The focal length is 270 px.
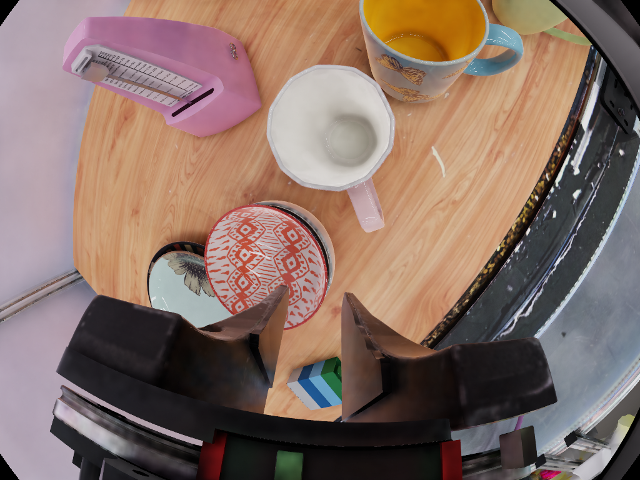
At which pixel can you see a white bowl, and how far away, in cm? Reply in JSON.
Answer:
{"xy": [332, 257], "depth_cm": 23.2}

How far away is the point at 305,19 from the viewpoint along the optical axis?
0.227 m

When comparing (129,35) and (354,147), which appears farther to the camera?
(354,147)

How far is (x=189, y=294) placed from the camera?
0.350m

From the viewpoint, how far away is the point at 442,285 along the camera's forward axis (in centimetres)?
27.7

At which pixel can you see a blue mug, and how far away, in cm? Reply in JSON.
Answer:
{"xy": [398, 50], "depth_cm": 21.2}

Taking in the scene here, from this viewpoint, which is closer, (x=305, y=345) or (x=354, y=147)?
(x=354, y=147)

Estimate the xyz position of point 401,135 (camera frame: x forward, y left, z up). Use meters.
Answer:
(0.245, -0.082, 0.105)

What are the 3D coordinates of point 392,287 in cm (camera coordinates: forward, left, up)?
(29.2, -8.2, -5.5)

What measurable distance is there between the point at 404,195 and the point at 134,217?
404mm

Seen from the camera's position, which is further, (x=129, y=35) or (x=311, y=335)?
(x=311, y=335)

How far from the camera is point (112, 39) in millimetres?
102

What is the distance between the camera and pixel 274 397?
0.397 meters

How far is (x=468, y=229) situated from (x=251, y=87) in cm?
28.0

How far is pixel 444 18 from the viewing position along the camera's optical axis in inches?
5.99

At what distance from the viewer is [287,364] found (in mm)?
364

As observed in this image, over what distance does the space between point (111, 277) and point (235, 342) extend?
21.80 inches

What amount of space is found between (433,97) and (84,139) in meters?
0.599

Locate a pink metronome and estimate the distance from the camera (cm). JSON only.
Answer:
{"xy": [110, 51], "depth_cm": 10.8}

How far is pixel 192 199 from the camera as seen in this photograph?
323 mm
